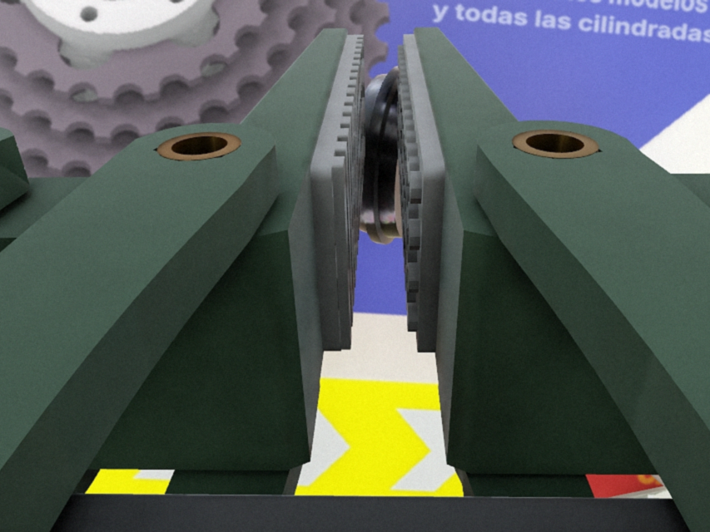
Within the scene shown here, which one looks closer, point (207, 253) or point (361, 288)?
point (207, 253)

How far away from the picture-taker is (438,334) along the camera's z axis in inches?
2.42

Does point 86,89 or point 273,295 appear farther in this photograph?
point 86,89

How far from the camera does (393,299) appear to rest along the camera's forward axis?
0.697ft

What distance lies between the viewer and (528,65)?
0.206 m

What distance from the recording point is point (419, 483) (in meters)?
0.219

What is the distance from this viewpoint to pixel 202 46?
0.202 m

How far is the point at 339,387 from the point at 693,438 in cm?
19.9

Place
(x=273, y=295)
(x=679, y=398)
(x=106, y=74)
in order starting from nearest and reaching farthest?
(x=679, y=398) < (x=273, y=295) < (x=106, y=74)

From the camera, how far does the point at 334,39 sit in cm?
10.3

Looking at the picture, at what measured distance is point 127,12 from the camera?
0.657 ft

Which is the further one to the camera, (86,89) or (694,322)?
(86,89)

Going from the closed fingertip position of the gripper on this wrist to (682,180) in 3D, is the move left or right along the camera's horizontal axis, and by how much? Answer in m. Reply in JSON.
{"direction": "right", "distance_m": 0.021}

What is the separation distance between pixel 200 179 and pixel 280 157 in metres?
0.017

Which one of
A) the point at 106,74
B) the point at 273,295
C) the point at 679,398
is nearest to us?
the point at 679,398

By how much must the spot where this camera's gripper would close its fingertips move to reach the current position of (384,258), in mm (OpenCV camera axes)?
(5, 30, 96)

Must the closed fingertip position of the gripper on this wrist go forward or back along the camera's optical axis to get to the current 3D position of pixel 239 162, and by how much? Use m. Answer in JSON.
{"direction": "back", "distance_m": 0.074}

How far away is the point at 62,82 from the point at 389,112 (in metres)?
0.136

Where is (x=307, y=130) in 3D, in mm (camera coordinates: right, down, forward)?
(-5, -14, 61)

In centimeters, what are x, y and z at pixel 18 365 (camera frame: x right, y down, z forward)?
(-1.3, 0.4, 2.3)

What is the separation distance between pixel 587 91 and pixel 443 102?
16.2 cm

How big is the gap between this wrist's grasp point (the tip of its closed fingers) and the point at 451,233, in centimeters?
7.3

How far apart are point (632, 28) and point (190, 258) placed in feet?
0.717

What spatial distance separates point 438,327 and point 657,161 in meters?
0.184

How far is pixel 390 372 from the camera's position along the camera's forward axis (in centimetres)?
21.5

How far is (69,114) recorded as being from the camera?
20.3 centimetres

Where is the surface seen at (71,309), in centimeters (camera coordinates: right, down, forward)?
(-1.2, 0.2, 2.6)
